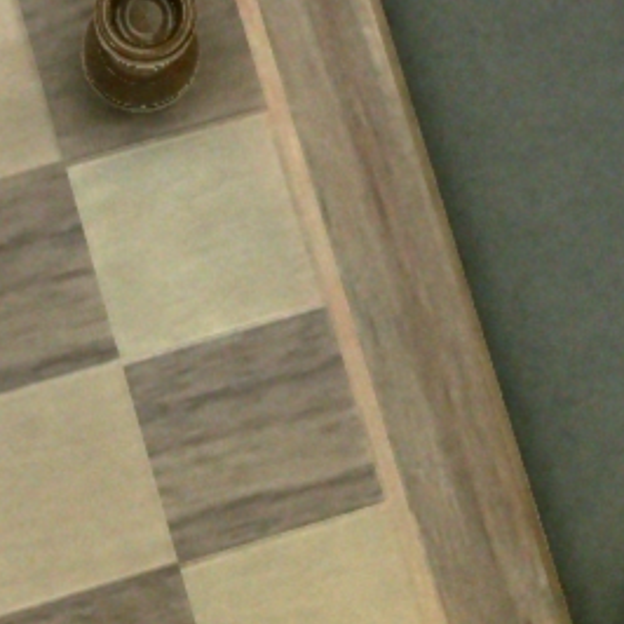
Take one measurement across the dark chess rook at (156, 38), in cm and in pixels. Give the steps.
Physical size ≈ 1.7 cm
Edge pixels: (82, 38), (199, 38)
Size in pixels = 199 - 82 = 117 px
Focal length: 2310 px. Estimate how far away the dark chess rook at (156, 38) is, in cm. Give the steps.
Distance from the camera = focal length · physical size / size in pixels = 2310 · 1.7 / 117 = 33.6 cm
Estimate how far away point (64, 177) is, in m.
0.34
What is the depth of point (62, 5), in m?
0.34
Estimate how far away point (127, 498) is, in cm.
32.8
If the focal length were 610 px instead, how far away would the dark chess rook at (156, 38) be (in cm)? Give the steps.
Distance from the camera = focal length · physical size / size in pixels = 610 · 1.7 / 117 = 8.9 cm
